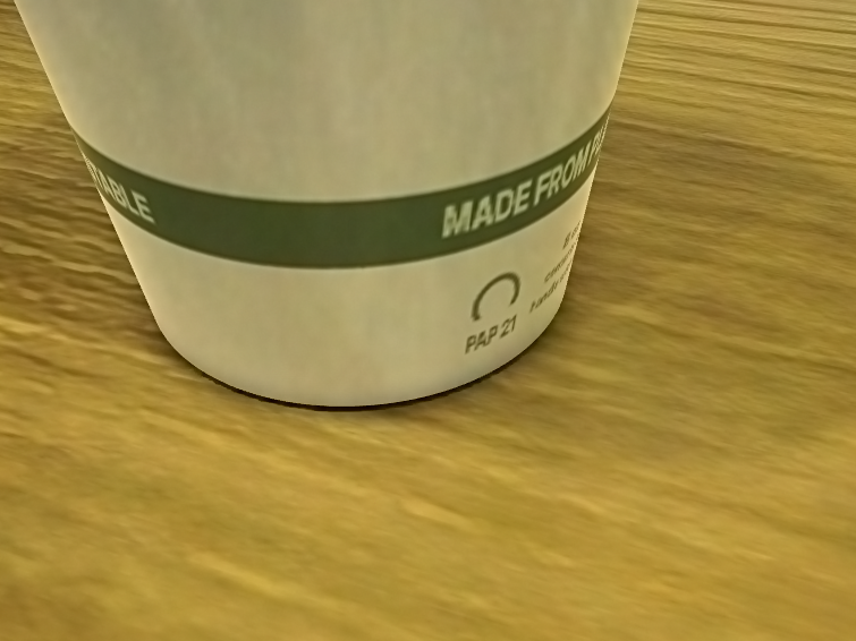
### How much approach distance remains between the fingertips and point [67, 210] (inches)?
Approx. 3.1in.

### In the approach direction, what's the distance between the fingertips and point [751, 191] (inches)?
Around 3.4in forward.

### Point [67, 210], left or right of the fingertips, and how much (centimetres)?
Just about 5.4cm to the left.

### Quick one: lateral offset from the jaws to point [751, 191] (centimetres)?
Something like 6.1cm to the right.

